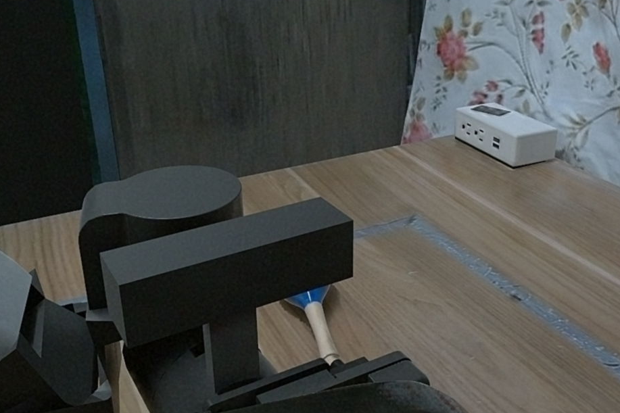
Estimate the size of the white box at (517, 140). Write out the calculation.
Physical span ≈ 15.5 cm
Endpoints: (455, 115), (554, 156)
Span in the image = √((554 - 455)² + (156 - 115)²) = 107 px
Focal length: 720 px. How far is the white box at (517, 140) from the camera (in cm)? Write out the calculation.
Distance from the camera = focal length × physical span / span in the image = 720 × 15.5 / 107 = 104.3 cm
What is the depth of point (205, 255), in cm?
24.9
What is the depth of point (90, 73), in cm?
199.1
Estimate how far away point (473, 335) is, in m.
0.623
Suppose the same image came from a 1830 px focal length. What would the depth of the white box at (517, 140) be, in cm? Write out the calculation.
Distance from the camera = focal length × physical span / span in the image = 1830 × 15.5 / 107 = 265.1 cm
